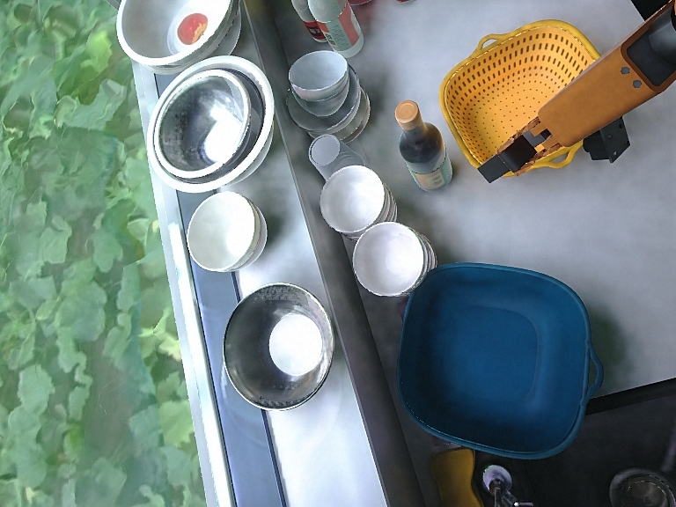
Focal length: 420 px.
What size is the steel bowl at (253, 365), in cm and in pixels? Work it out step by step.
Physical size: about 16.9 cm
Opposite edges: (278, 282), (278, 411)
Size in pixels = 411 - 282 = 129 px
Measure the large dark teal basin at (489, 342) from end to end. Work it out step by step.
Physical size: about 25.8 cm
Opposite edges: (482, 451), (519, 268)
Size in pixels = sqrt((519 - 482)^2 + (451 - 268)^2) = 187 px
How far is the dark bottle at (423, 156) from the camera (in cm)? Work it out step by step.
Physical size: about 6.4 cm
Opposite edges: (406, 165), (445, 147)
Size in pixels = sqrt((445 - 406)^2 + (165 - 147)^2) = 43 px
Depth = focal length * physical size / size in pixels = 420 * 6.4 / 43 = 62.5 cm
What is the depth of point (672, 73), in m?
0.271
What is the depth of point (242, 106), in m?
0.680
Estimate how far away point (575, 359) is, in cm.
57.9
